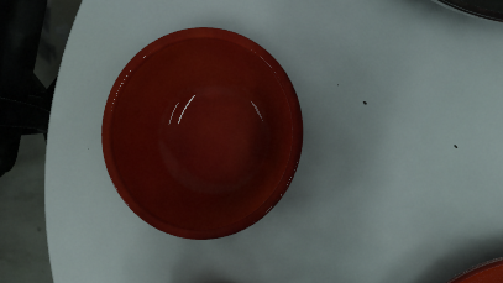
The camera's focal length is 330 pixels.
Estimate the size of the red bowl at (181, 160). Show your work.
Real size ≈ 16.5 cm
Edge pixels: (202, 27), (202, 239)
Size in pixels = 239 − 27 = 212 px
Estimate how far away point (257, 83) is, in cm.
28.8
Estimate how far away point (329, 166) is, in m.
0.303
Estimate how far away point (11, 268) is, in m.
1.183
